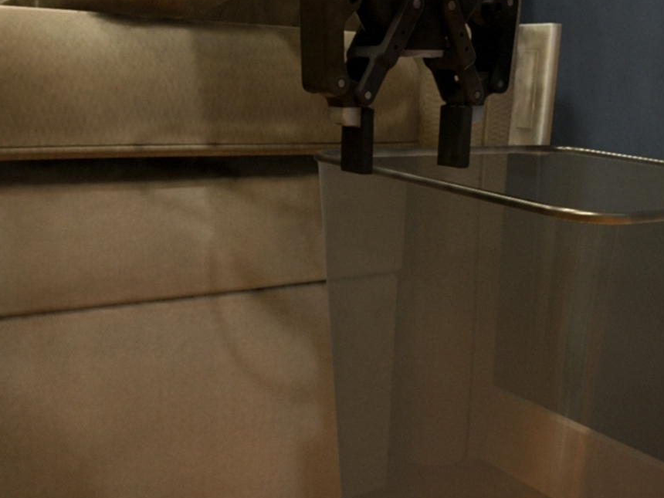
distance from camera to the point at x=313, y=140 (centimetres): 71.5
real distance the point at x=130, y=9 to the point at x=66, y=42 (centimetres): 11.7
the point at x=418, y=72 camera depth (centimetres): 78.2
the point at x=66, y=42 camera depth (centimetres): 59.3
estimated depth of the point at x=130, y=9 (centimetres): 69.6
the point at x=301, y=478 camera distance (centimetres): 79.2
